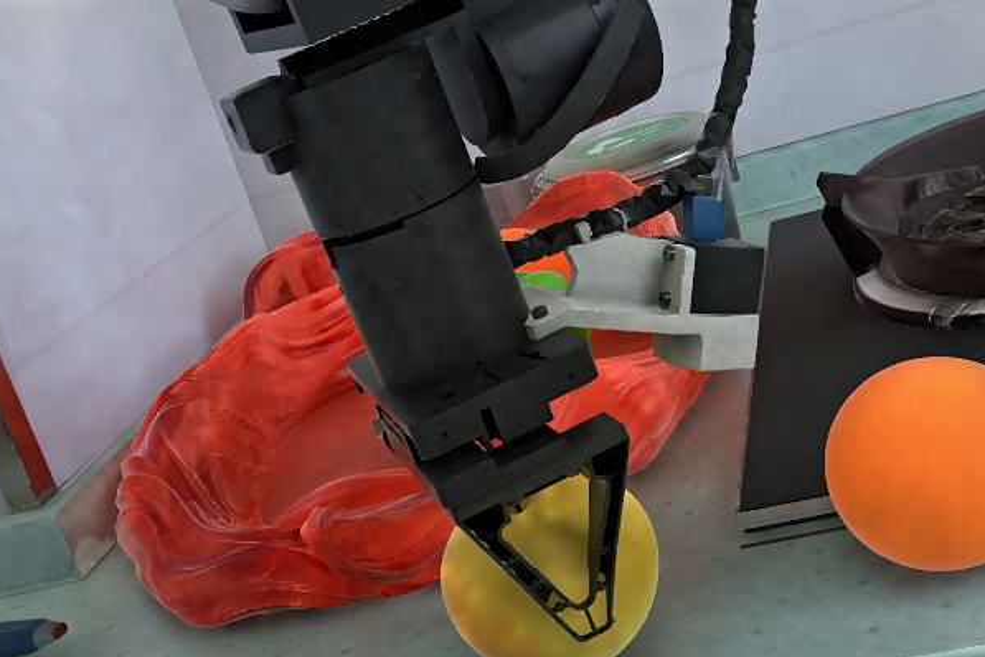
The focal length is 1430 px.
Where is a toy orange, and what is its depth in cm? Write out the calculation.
Position in the image: (901, 434)
Endpoints: (940, 356), (940, 570)
Size in pixels = 570 − 356 = 214 px
True size ≈ 7.5 cm
Depth = focal length × true size ÷ size in pixels = 1430 × 7.5 ÷ 214 = 50.1 cm
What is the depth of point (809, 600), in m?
0.53
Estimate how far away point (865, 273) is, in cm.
79.2
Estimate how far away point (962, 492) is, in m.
0.48
